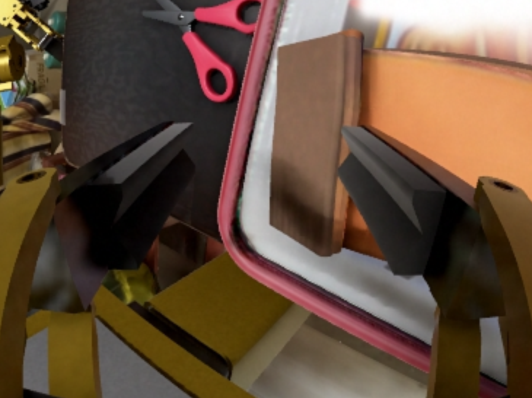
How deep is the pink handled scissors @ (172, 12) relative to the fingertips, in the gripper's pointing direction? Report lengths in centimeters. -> approximately 14.4 cm
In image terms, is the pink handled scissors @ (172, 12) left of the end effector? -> yes
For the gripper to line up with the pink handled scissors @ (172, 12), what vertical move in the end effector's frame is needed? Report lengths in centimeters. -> up: 8.2 cm
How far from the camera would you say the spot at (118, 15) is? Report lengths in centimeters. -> approximately 24.0 cm
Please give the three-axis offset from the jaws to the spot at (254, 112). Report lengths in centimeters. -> left: 0.8 cm, up: 0.2 cm, forward: 8.4 cm
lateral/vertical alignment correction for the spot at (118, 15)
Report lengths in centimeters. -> left: 14.3 cm, up: 9.8 cm
